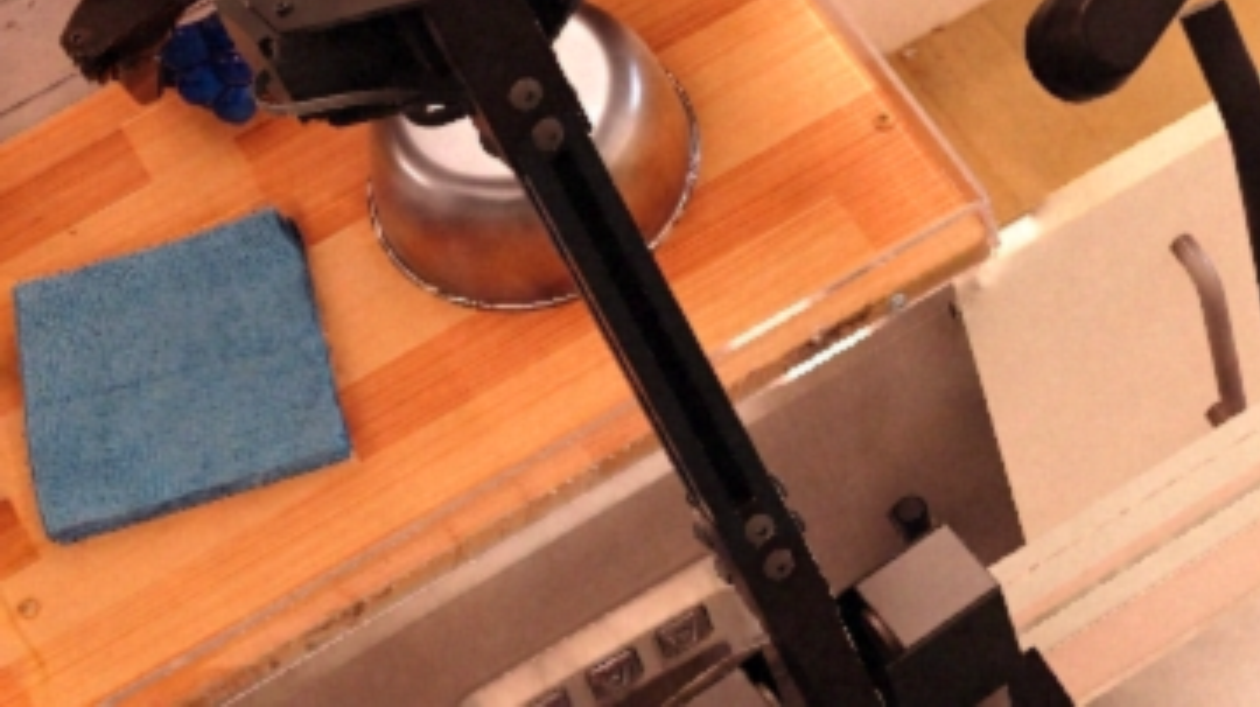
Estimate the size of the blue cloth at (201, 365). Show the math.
True size: about 10.6 cm
Edges: (24, 421), (321, 328)
Apparent size = sqrt((321 - 24)^2 + (421 - 328)^2) = 311 px
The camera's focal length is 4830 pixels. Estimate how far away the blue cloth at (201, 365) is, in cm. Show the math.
Distance from the camera = focal length * true size / apparent size = 4830 * 10.6 / 311 = 164.6 cm
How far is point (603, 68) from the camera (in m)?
1.66
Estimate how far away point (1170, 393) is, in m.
1.87
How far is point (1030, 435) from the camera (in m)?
1.83
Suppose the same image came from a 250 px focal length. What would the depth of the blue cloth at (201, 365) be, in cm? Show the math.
Distance from the camera = focal length * true size / apparent size = 250 * 10.6 / 311 = 8.5 cm
